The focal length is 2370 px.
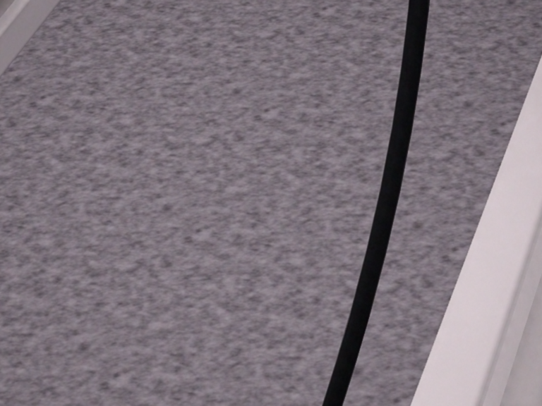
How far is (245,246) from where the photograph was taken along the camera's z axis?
143.5 cm

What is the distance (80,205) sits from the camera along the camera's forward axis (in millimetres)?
1494

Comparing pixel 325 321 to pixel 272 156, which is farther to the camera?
pixel 272 156

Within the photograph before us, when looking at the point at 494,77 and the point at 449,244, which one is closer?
the point at 449,244

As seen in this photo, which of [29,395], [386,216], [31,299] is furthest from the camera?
[31,299]

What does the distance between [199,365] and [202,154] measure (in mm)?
248

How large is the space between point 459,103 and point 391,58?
3.40 inches

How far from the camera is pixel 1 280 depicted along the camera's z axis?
1.421 meters

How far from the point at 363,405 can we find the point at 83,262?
236mm

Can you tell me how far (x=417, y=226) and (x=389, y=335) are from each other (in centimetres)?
12.1

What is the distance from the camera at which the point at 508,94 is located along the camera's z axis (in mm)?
1582

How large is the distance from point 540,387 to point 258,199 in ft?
4.054

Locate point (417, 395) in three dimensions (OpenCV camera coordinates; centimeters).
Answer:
(1.5, 1.9, 23.9)

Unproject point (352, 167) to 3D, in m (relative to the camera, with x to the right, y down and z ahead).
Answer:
(0.052, -0.023, 1.510)

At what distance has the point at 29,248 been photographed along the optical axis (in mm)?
1452

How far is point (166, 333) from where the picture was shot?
135.6cm

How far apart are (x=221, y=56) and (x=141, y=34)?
73 mm

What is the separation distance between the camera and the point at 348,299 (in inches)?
54.07

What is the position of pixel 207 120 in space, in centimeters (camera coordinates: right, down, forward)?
(-4.3, -5.5, 158.1)

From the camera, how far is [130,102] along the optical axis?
1.613m

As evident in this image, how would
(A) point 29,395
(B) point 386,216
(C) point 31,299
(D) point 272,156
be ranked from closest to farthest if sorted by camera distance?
(B) point 386,216, (A) point 29,395, (C) point 31,299, (D) point 272,156

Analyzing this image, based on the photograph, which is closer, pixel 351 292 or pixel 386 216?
pixel 386 216

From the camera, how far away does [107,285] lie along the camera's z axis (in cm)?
140.7
